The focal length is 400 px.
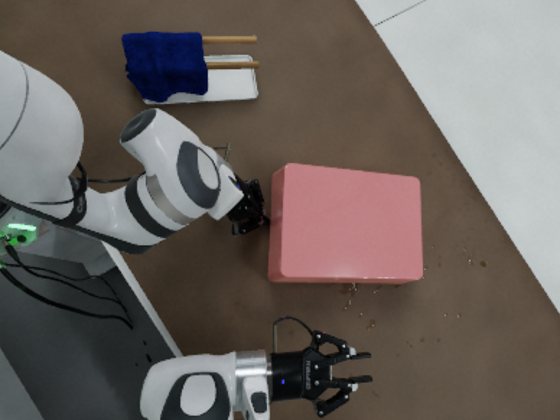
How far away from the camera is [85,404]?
58.08 inches

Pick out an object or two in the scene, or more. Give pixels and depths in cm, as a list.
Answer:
- pink box (306, 204): 78.6 cm
- blue towel (160, 68): 81.2 cm
- white towel rack (240, 84): 94.2 cm

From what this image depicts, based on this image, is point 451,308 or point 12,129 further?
point 451,308

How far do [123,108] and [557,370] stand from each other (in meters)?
1.194

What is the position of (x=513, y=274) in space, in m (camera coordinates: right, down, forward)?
(0.604, 0.168, 0.931)

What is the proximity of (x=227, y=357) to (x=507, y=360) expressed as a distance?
2.266 ft

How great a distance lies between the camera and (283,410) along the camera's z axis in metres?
0.822

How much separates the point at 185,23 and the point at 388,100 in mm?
516

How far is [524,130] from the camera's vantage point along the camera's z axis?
101.6 centimetres

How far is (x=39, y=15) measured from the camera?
931mm

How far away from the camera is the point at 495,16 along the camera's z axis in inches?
42.41

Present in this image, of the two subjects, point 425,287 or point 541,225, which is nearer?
point 425,287

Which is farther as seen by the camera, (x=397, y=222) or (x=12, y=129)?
(x=397, y=222)

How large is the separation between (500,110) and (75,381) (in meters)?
1.621

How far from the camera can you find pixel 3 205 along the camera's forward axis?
2.703 feet

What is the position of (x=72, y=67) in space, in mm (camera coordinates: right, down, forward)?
(-419, -300, 915)

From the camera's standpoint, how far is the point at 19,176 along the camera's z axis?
0.412 metres

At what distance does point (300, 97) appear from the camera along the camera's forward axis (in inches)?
37.66
